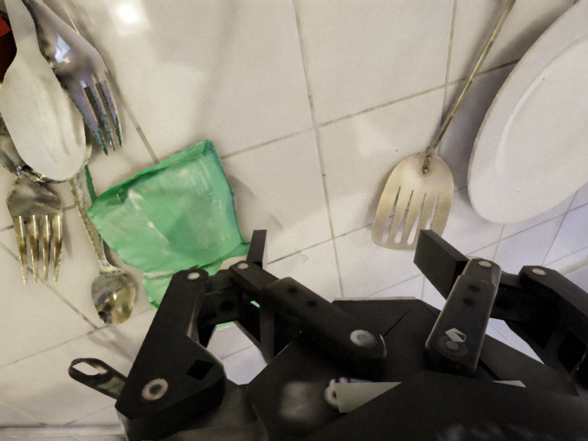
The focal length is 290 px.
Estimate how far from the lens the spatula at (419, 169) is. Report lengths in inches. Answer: 10.0 inches
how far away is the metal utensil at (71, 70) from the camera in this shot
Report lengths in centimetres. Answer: 13.0 centimetres
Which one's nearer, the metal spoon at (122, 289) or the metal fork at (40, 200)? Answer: the metal fork
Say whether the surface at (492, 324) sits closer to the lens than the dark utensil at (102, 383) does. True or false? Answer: false
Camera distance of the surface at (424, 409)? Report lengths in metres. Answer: 0.039 metres
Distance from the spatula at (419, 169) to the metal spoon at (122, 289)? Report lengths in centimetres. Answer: 26.8 centimetres
